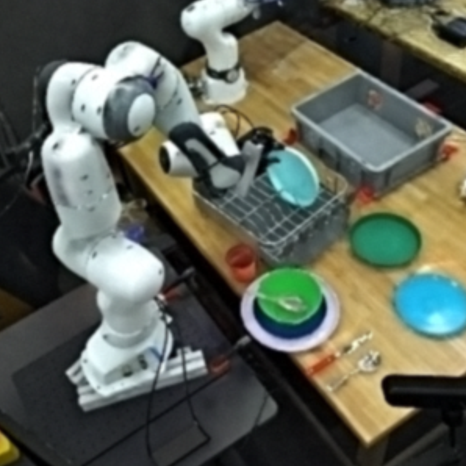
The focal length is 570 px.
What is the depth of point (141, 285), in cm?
102.1
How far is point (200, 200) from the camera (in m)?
1.638
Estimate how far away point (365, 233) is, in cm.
157.9
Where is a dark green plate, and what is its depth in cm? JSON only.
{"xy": [396, 246], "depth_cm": 153.2}
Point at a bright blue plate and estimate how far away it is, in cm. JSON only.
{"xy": [432, 311], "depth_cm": 138.1}
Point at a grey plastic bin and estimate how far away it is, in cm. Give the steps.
Location: (354, 129)
Opposite edges: (305, 97), (425, 168)
Apparent size = sqrt((425 - 305)**2 + (168 - 97)**2) = 139 px
Physical size ~ 42.7 cm
Depth = focal length * physical size / apparent size = 570 * 42.7 / 139 = 175.1 cm
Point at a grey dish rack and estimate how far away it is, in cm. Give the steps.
Location: (255, 222)
Opposite edges: (226, 231), (356, 194)
Apparent size = sqrt((356 - 226)**2 + (231 - 194)**2) = 135 px
Physical size ~ 36.0 cm
Depth = focal length * physical size / apparent size = 570 * 36.0 / 135 = 152.0 cm
